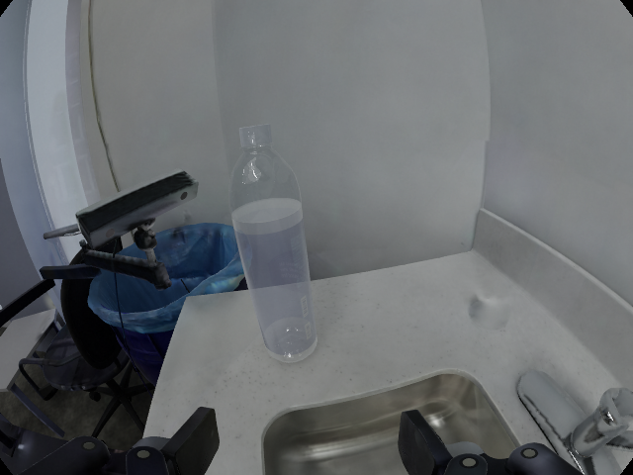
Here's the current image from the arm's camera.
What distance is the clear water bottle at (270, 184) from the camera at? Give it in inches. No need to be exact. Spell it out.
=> nine inches
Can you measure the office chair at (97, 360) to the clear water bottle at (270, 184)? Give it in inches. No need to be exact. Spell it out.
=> thirty-four inches
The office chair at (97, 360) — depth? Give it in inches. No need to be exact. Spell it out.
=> twenty-three inches
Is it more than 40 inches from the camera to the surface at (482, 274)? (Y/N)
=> N
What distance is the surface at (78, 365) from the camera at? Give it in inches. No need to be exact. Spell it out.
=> twenty-six inches
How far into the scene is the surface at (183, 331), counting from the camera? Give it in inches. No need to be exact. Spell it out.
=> fifteen inches
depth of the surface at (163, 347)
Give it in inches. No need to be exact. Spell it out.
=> twenty-one inches
